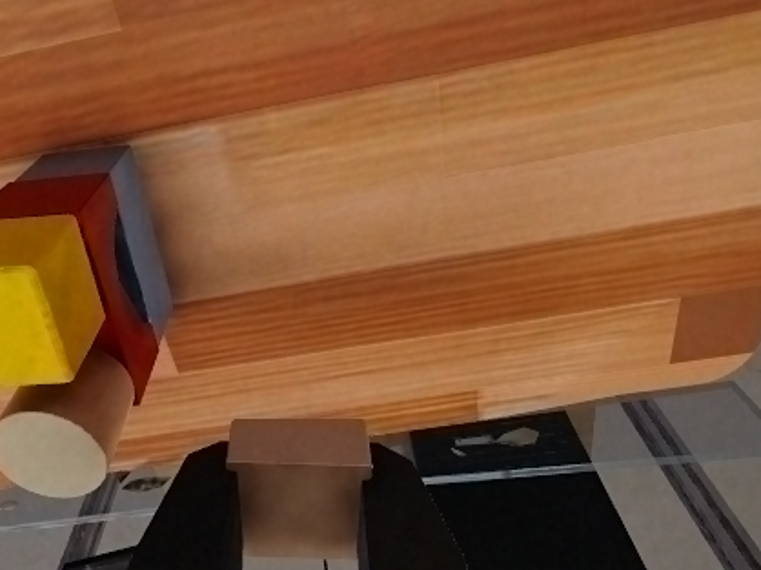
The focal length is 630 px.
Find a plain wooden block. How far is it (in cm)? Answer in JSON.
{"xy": [328, 470], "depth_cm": 12.7}
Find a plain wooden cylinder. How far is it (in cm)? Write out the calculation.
Location: (79, 443)
Endpoints: (11, 400), (119, 440)
Apparent span = sqrt((119 - 11)^2 + (440 - 400)^2) = 115 px
Actual span ≈ 2.8 cm
Distance from the camera = focal length * actual span / apparent span = 630 * 2.8 / 115 = 15.3 cm
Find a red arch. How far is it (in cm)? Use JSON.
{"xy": [93, 212], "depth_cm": 16.0}
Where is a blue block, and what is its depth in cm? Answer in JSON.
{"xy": [141, 290], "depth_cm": 19.6}
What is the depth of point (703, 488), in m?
0.491
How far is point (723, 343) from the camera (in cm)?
24.0
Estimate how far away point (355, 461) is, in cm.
12.7
